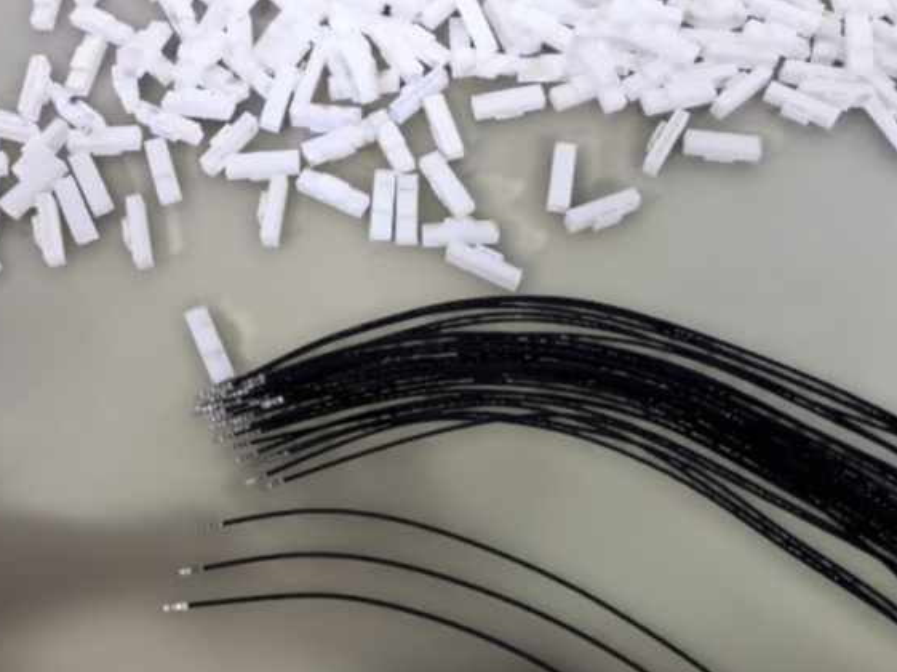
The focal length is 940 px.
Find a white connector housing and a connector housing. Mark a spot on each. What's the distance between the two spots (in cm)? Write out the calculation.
White connector housing: pixel (211, 341), depth ~ 32.9 cm
Connector housing: pixel (74, 215), depth ~ 35.4 cm
Gap across the image ~ 7.3 cm
Depth gap = 35.4 - 32.9 = 2.5 cm
Total distance = sqrt(gap across the image**2 + depth gap**2) = sqrt(7.3**2 + 2.5**2) = 7.7 cm
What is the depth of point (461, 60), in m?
0.373
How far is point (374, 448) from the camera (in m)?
0.316
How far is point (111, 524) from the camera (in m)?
0.309
